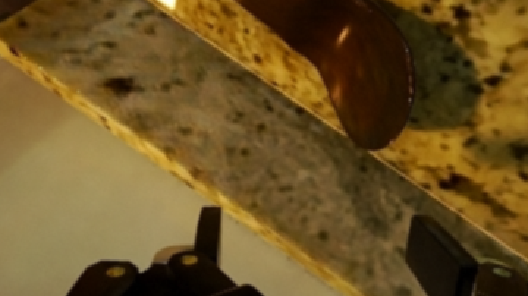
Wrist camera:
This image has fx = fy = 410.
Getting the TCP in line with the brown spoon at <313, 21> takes 1.3 cm right and 8.2 cm up.
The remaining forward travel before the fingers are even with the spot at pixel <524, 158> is 8.2 cm.
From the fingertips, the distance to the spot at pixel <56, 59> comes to 19.5 cm.
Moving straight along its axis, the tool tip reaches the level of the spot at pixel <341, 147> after 13.5 cm.
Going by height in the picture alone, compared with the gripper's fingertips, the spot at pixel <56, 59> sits higher.
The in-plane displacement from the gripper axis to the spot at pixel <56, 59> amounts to 14.6 cm left and 6.0 cm up.
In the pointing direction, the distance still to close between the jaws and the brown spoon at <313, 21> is 9.5 cm.
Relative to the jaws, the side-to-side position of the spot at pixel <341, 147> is 4.3 cm right.
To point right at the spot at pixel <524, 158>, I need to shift 14.1 cm right and 0.2 cm up.
